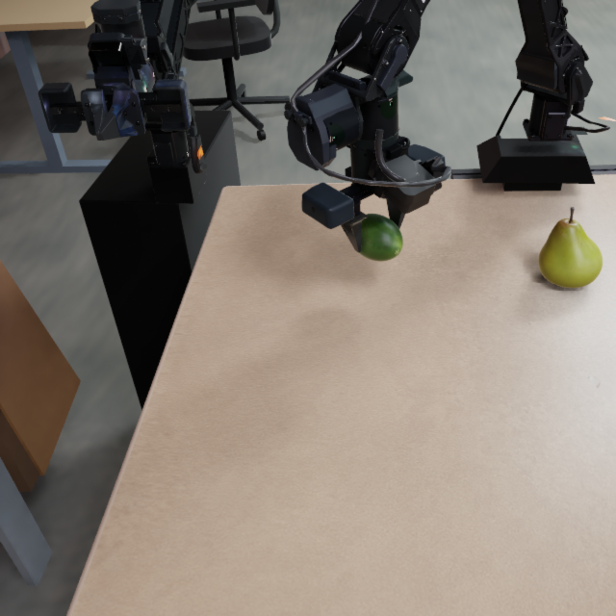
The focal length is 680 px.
| distance camera to the dark green lime at pixel (386,236) | 841mm |
| larger camera distance the green pear at pixel (561,264) or the spot at (92,549) | the green pear at pixel (561,264) |
| the spot at (326,573) distance from viewpoint | 607mm |
| the spot at (496,582) z distance from camera | 590mm |
| depth to the spot at (589,450) | 692mm |
